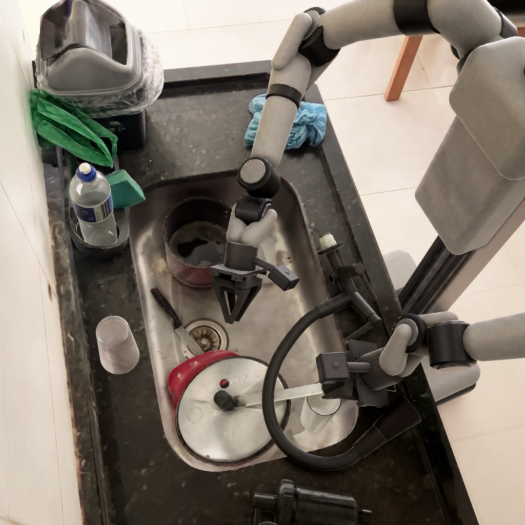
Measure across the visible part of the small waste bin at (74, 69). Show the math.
Physical size ≈ 18.3 cm
Edge pixels: (72, 108), (132, 25)
Size in the image = sqrt((132 - 72)^2 + (108 - 25)^2) = 102 px
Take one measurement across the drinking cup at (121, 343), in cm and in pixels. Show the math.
Physical size ≈ 5.6 cm
Edge pixels: (98, 348), (135, 341)
Size in the image = sqrt((135 - 98)^2 + (348 - 341)^2) = 38 px
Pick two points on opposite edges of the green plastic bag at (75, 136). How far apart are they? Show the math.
Physical size ≈ 15.4 cm
Edge pixels: (31, 113), (114, 157)
Size in the image = sqrt((114 - 31)^2 + (157 - 113)^2) = 94 px
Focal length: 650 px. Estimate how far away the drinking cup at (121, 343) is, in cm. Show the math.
Depth = focal length * physical size / size in the image = 650 * 5.6 / 38 = 95.8 cm
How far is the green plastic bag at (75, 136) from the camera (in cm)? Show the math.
Depth = focal length * physical size / size in the image = 650 * 15.4 / 94 = 106.5 cm
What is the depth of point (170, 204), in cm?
128.6
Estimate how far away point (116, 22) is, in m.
1.15
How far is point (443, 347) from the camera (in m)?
0.88
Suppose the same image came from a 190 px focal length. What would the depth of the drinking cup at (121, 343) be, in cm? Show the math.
Depth = focal length * physical size / size in the image = 190 * 5.6 / 38 = 28.0 cm
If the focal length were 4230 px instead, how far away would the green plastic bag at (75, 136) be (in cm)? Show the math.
Depth = focal length * physical size / size in the image = 4230 * 15.4 / 94 = 693.0 cm
